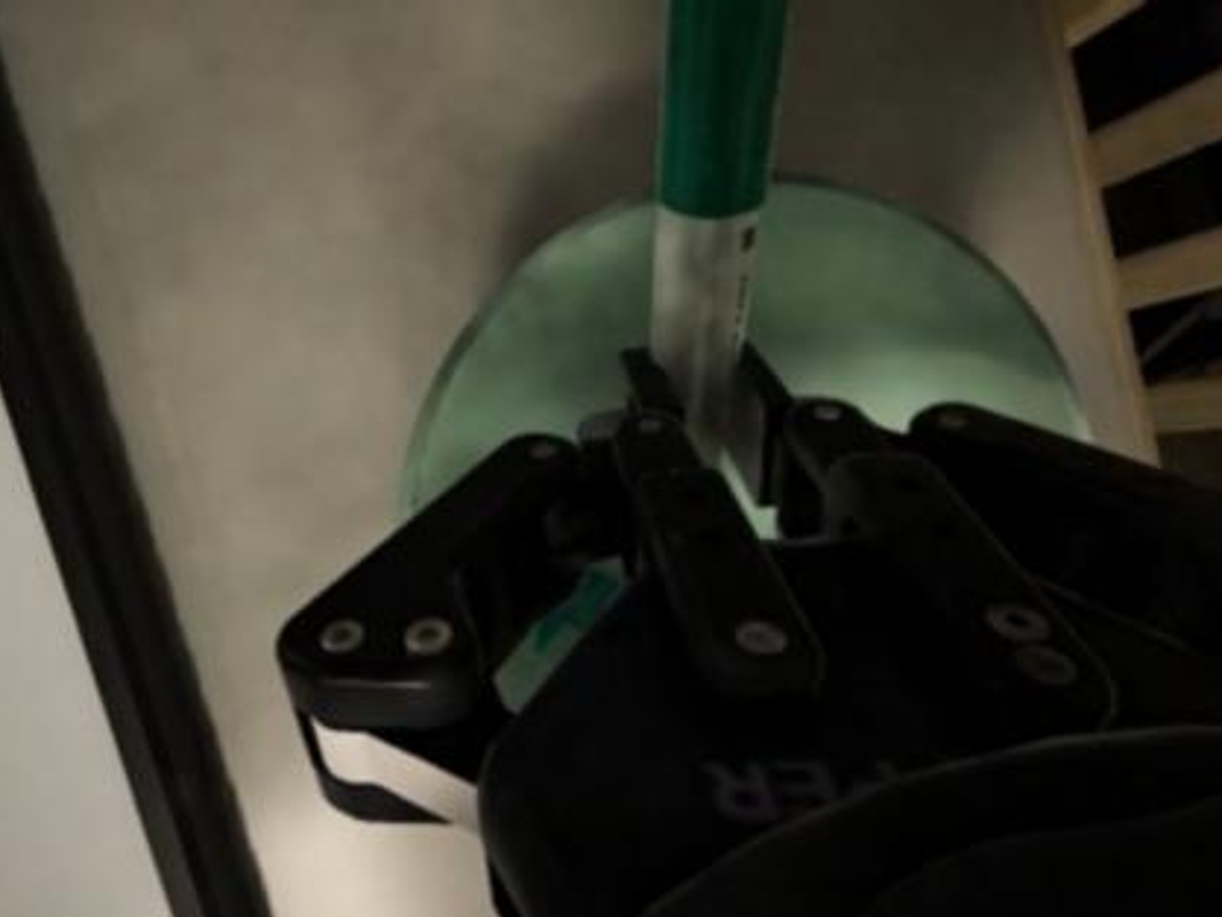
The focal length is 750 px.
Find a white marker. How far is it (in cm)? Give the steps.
Position in the image: (695, 300)
Endpoints: (651, 331), (740, 339)
Size in the image = sqrt((740 - 651)^2 + (339 - 331)^2) = 89 px
True size ≈ 1.8 cm
Distance from the camera = focal length * true size / size in the image = 750 * 1.8 / 89 = 15.2 cm
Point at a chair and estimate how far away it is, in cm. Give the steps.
Position in the image: (1167, 121)
Endpoints: (1186, 83), (1215, 140)
Size in the image = sqrt((1215 - 1186)^2 + (140 - 83)^2) = 64 px
True size ≈ 2.5 cm
Distance from the camera = focal length * true size / size in the image = 750 * 2.5 / 64 = 29.3 cm
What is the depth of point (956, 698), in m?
0.075
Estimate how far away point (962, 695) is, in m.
0.074
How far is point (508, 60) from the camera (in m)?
0.218
